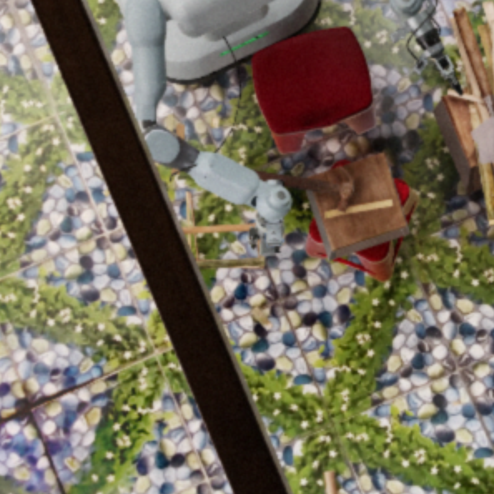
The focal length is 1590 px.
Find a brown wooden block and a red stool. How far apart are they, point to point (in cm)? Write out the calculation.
Brown wooden block: pixel (383, 230), depth ~ 438.2 cm
Red stool: pixel (295, 88), depth ~ 458.5 cm
Gap across the image ~ 47.5 cm
Depth gap = 458.5 - 438.2 = 20.3 cm
Distance = sqrt(gap across the image**2 + depth gap**2) = sqrt(47.5**2 + 20.3**2) = 51.7 cm
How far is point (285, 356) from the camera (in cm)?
474.4
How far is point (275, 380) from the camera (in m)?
4.735
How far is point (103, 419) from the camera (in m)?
4.767
